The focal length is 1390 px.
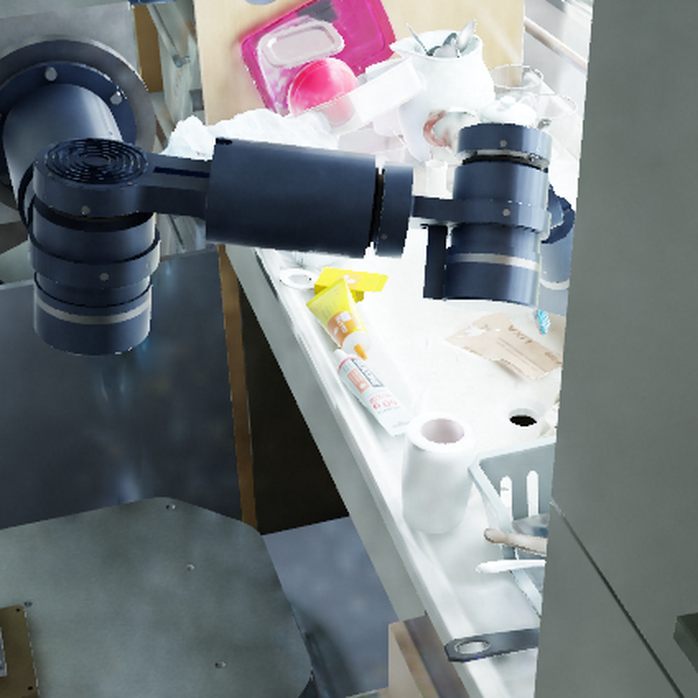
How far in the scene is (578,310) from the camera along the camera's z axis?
0.821 metres

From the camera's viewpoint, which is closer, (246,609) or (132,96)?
(132,96)

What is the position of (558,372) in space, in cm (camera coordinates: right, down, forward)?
(26.9, 3.1, 178.2)

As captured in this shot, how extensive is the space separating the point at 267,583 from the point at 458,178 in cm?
101.5

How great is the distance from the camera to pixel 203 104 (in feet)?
7.040

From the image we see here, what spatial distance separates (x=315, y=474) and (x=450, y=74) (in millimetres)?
843

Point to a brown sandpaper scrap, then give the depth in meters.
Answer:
(494, 348), 1.829 meters

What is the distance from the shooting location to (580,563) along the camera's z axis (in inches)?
35.16

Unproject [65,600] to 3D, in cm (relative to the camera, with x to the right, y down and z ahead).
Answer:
(-39.7, 35.1, 193.0)

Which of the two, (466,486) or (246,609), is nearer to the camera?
(466,486)

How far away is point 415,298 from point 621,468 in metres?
1.049

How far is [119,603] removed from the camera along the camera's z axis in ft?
6.308

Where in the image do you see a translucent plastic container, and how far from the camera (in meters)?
(351, 116), 1.855 meters

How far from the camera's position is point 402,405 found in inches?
59.58

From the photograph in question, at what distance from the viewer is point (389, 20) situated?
204.7 centimetres

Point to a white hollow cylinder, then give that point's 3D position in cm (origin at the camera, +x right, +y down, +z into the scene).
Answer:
[446,445], at (9.2, 9.0, 129.9)

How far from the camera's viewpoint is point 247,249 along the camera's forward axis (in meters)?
1.995

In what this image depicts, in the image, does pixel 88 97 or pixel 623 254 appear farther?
pixel 88 97

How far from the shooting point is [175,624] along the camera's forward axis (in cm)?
188.7

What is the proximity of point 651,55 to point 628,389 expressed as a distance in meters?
0.191
